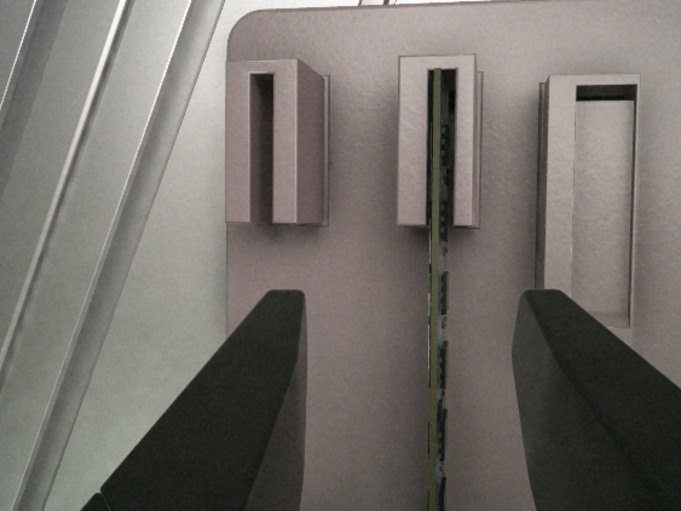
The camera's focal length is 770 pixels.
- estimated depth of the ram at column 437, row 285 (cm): 14.7
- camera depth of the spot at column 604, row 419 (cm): 6.2
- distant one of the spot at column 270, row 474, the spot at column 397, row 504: spot at column 397, row 504
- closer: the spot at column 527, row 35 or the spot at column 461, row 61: spot at column 461, row 61
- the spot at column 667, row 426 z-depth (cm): 6.1
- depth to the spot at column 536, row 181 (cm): 17.1
